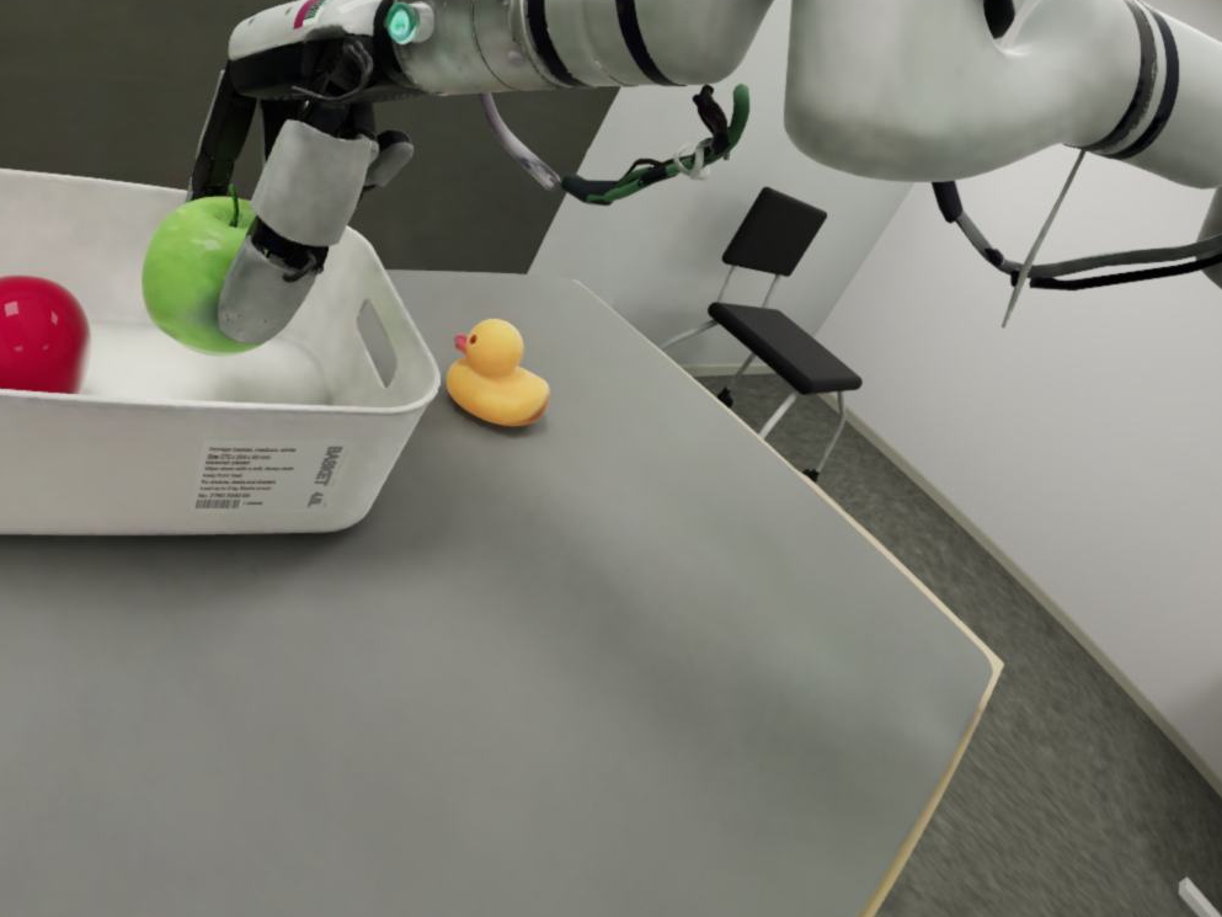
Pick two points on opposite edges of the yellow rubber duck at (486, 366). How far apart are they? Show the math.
Real size ≈ 7.1 cm
Opposite edges: (469, 334), (518, 425)
Size in the image = sqrt((518 - 469)^2 + (425 - 334)^2) = 103 px
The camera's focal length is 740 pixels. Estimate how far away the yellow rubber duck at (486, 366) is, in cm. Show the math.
Distance = focal length * real size / size in the image = 740 * 7.1 / 103 = 51.0 cm
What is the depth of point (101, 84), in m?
0.487
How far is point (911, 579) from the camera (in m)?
0.638
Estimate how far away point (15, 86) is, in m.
0.430
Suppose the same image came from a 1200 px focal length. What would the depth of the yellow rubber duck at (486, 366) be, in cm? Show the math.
Distance = focal length * real size / size in the image = 1200 * 7.1 / 103 = 82.7 cm
